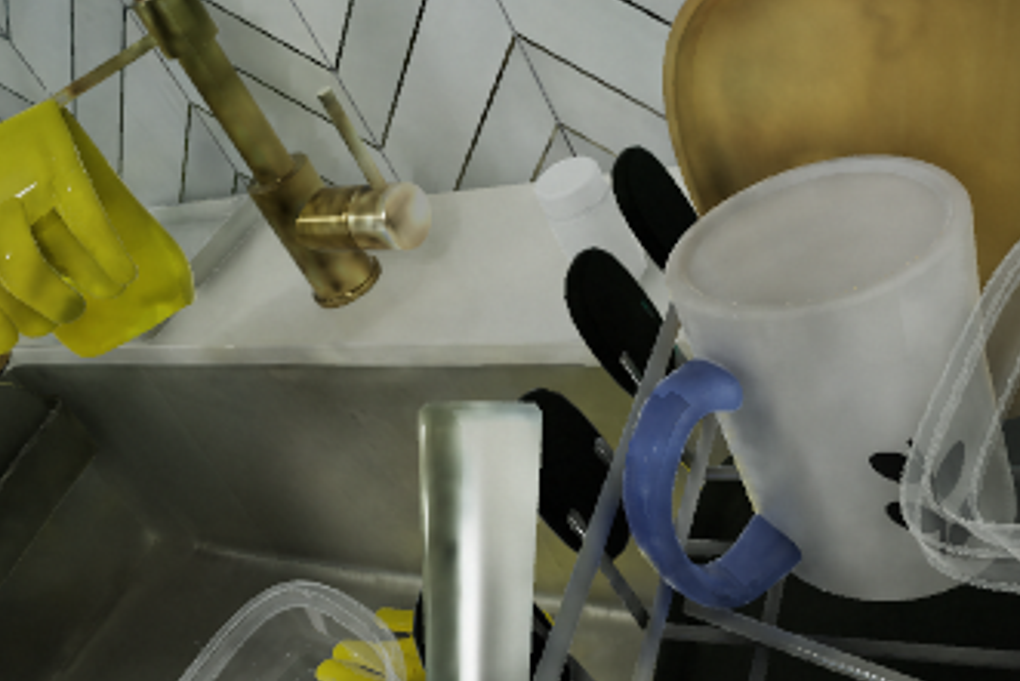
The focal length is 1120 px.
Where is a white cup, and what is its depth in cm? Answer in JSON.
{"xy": [781, 294], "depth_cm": 29.0}
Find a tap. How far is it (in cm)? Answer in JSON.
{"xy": [161, 7], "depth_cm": 61.5}
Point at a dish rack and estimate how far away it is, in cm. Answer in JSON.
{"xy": [617, 306], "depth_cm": 37.5}
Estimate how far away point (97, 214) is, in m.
0.597
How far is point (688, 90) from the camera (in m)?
0.353
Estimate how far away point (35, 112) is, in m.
0.597
